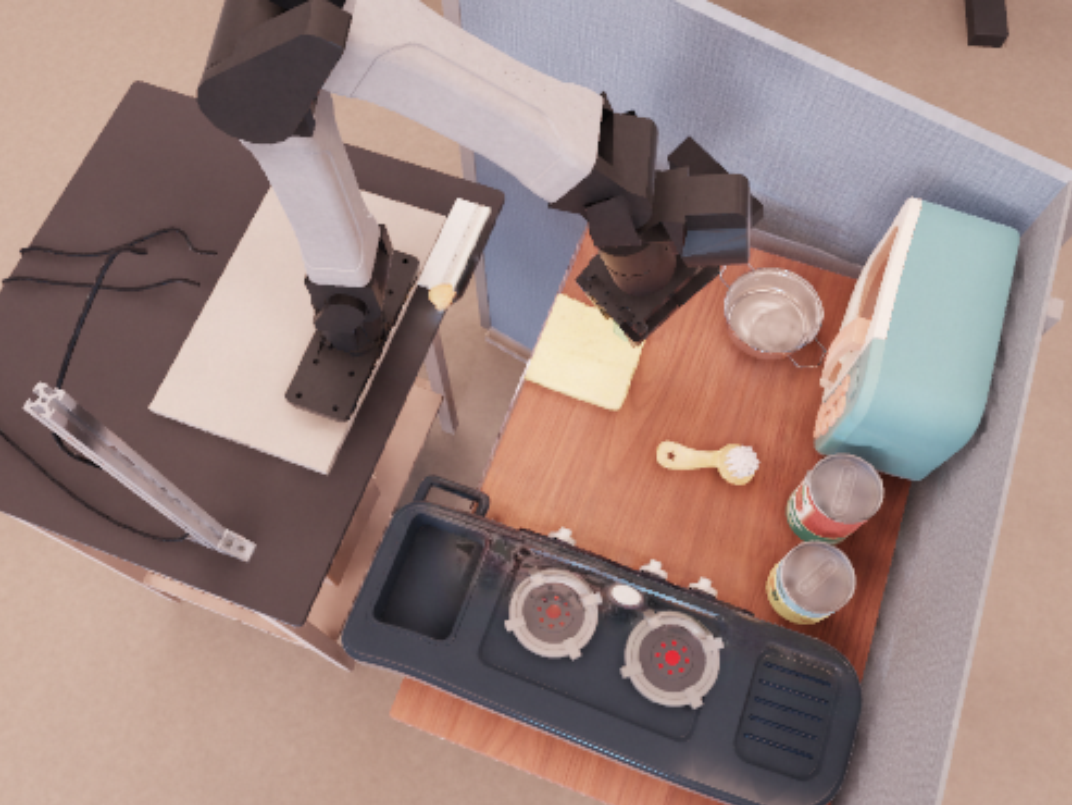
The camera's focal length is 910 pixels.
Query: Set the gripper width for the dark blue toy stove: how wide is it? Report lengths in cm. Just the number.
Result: 17.6
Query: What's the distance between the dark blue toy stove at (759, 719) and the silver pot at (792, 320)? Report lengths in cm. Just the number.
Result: 41.7
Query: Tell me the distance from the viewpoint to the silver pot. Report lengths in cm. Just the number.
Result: 95.8
